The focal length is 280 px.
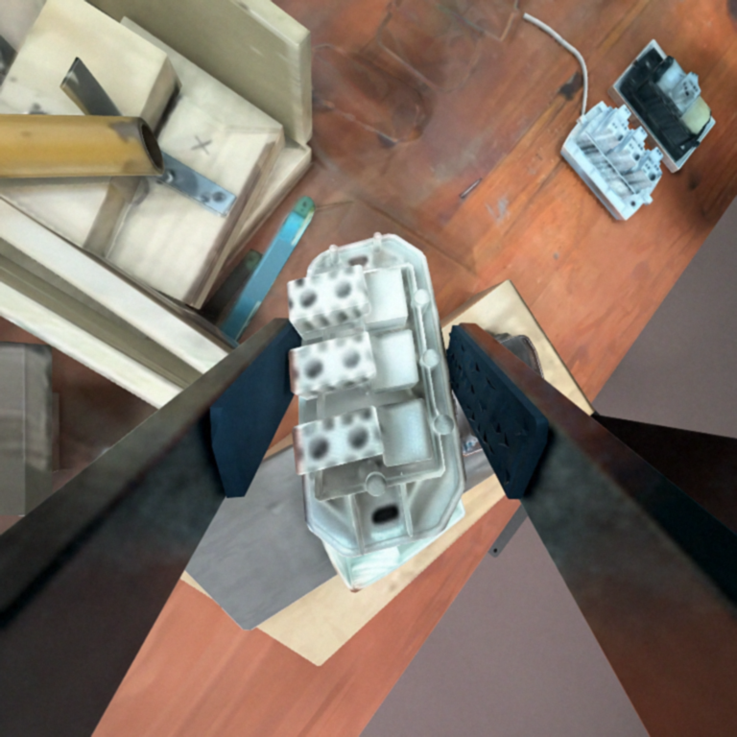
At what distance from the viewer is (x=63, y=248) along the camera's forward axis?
0.160 meters

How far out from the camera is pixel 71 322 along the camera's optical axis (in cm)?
16.1

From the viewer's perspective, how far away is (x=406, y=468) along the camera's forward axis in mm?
82

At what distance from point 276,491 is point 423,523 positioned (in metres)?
0.132

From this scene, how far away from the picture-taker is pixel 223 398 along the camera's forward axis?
0.151 ft

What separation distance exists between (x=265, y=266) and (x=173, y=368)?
112mm

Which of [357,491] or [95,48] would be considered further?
[95,48]

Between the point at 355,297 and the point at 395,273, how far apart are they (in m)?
0.018

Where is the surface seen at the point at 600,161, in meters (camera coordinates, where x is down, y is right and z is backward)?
(-0.214, 0.240, -0.287)

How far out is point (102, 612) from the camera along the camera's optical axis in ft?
0.090

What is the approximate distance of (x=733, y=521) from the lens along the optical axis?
0.292 m

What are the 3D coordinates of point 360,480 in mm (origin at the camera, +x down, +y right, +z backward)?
(33, -2, -82)

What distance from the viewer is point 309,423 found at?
0.229ft

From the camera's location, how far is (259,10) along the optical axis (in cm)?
15.6

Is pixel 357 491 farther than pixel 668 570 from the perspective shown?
Yes

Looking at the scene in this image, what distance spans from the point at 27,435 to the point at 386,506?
20.5 centimetres

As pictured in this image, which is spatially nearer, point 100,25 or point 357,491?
point 357,491
